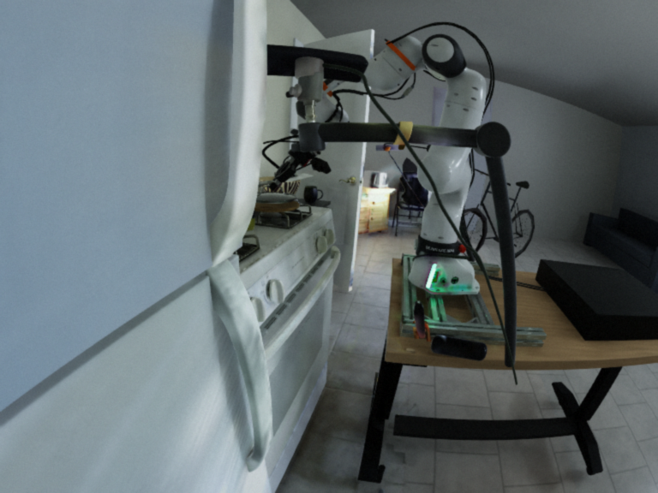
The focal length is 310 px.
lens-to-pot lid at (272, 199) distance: 95.5 cm
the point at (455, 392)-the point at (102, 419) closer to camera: the point at (102, 419)
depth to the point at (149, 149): 20.3 cm
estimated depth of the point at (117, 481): 17.6 cm
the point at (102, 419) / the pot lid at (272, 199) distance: 83.2 cm
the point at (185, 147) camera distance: 24.3 cm
